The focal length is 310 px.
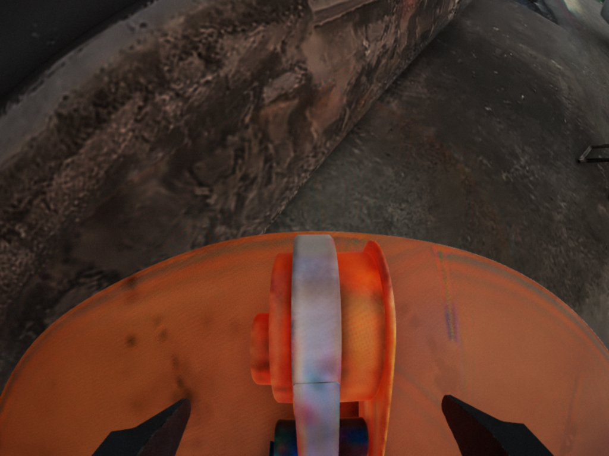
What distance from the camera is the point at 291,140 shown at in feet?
2.577

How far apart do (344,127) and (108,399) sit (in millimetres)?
1031

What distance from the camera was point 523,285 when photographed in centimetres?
21.7

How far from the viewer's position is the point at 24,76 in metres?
0.268

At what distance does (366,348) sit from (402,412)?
3.92 inches

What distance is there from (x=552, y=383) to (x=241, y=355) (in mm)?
245

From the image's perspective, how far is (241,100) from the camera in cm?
55.3

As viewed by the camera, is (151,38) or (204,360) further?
(151,38)

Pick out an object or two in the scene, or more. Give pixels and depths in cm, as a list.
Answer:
- orange tape dispenser [325,358]: 11.0 cm

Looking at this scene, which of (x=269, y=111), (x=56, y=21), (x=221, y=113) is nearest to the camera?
(x=56, y=21)

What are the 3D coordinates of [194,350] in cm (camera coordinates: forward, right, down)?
(19.7, -7.7, 8.5)

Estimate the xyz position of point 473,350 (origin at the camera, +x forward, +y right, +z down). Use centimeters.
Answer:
(19.4, 12.3, 8.9)

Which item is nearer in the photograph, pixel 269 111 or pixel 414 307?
pixel 414 307

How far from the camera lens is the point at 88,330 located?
200 mm

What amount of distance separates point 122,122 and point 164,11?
194 mm

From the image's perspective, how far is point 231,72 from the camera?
490 mm

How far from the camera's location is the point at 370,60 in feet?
3.151

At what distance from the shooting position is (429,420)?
6.72 inches
